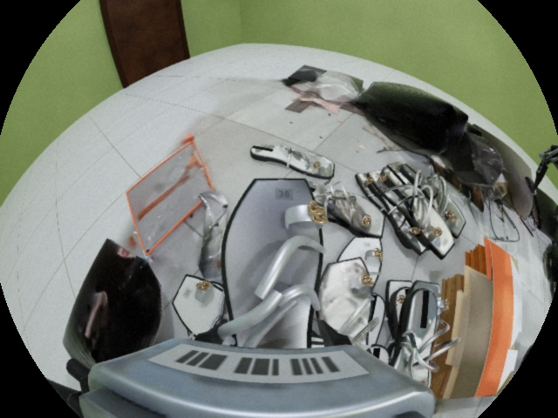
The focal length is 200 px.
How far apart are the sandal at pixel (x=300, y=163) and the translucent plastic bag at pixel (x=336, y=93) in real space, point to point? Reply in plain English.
Straight-line distance, the sandal at pixel (x=300, y=163) to the translucent plastic bag at pixel (x=336, y=93): 50.7 centimetres.
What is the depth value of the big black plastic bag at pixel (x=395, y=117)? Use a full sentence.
The z-distance from the camera to the big black plastic bag at pixel (x=395, y=117) is 55.8 centimetres.
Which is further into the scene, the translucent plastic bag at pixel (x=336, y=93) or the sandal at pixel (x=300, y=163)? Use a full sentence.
When the translucent plastic bag at pixel (x=336, y=93) and the sandal at pixel (x=300, y=163) are compared by camera distance, the farther is the translucent plastic bag.
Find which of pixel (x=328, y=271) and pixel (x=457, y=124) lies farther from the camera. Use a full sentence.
Of pixel (x=328, y=271) and pixel (x=457, y=124), the one farther from the camera is pixel (x=457, y=124).
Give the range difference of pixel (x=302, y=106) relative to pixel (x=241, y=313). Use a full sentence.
The depth of pixel (x=302, y=106) exceeds that of pixel (x=241, y=313) by 62.9 centimetres.
